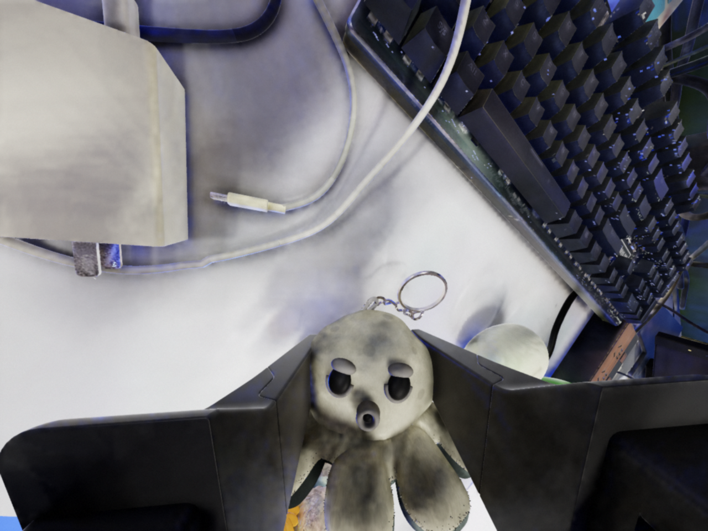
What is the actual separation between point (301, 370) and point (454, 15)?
6.71 inches

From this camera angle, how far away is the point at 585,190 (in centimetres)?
15.5

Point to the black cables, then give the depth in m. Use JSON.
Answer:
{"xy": [255, 29], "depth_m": 0.095}

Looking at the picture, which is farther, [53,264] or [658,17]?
[658,17]

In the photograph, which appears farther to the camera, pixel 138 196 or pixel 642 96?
pixel 642 96

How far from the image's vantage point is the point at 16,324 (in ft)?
0.30

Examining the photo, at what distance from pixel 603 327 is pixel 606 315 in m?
0.05

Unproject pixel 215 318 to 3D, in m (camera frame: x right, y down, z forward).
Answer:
(-0.080, 0.031, 0.119)

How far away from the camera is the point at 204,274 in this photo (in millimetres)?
112

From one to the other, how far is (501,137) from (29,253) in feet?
0.77

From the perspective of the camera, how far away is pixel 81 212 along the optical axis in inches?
2.73

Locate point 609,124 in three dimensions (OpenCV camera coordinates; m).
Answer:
(0.179, -0.098, 0.144)

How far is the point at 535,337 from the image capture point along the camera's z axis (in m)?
0.18

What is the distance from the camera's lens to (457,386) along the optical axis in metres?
0.07

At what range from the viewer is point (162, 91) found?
74mm

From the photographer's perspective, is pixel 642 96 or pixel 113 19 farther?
pixel 642 96

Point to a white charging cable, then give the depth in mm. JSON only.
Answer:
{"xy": [205, 262], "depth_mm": 108}

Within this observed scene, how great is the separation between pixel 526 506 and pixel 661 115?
0.28 meters

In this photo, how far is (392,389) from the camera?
70 millimetres
